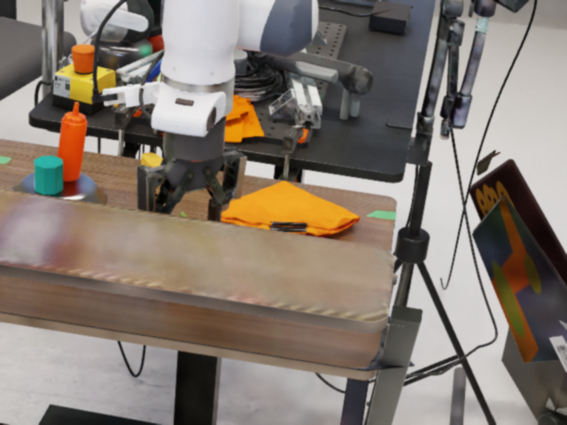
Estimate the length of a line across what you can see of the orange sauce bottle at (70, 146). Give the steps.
True size ~ 11.3 cm
Endpoints: (67, 181), (76, 102)
Apparent size = sqrt((76 - 67)**2 + (181 - 102)**2) = 80 px
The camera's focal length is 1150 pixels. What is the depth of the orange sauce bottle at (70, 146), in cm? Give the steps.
Depth = focal length * true size / apparent size = 1150 * 11.3 / 80 = 162.4 cm
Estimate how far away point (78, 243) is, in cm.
123.7
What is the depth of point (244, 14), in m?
1.355
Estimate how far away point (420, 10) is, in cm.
251.5
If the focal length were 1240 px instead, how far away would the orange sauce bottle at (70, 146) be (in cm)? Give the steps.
Depth = focal length * true size / apparent size = 1240 * 11.3 / 80 = 175.2 cm
